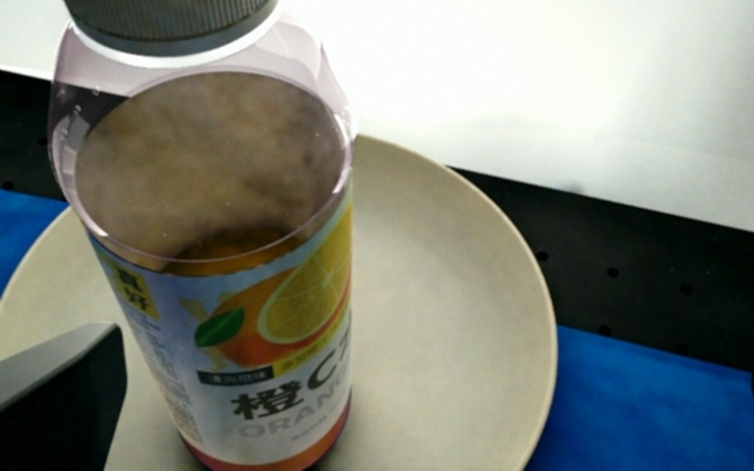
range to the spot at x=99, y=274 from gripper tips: 24.8 centimetres
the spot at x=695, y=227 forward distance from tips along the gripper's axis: 23.7 centimetres
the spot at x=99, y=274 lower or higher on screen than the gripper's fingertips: higher
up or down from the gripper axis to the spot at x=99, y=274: down
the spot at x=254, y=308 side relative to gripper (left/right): left
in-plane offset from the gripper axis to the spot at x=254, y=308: left by 3.6 centimetres / down by 2.5 centimetres
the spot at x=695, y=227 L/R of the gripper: right
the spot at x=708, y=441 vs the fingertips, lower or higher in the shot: lower
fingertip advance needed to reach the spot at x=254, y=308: 7.0 centimetres
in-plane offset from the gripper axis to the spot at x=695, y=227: right by 13.3 centimetres / down by 6.6 centimetres
